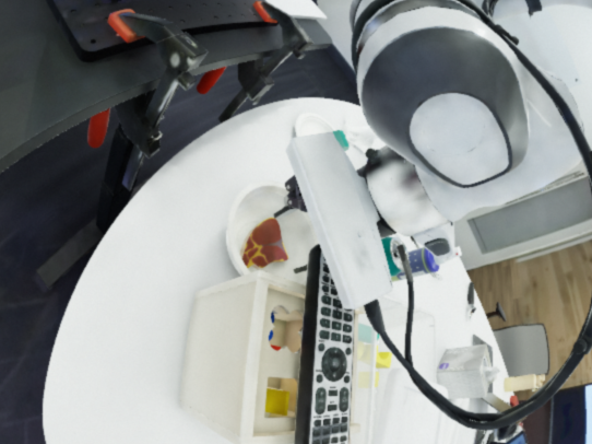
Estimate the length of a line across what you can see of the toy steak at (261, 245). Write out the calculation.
Real span ≈ 5.4 cm
Edge pixels: (255, 226), (267, 265)
Apparent span = √((267 − 255)² + (265 − 226)²) = 41 px
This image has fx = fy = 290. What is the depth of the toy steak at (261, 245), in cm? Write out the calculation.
Distance = focal length × real span ÷ apparent span = 290 × 5.4 ÷ 41 = 38.2 cm
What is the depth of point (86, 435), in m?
0.17
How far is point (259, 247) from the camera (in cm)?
37.4
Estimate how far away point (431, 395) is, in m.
0.17
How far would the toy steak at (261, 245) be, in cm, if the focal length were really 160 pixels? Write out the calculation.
Distance = focal length × real span ÷ apparent span = 160 × 5.4 ÷ 41 = 21.1 cm
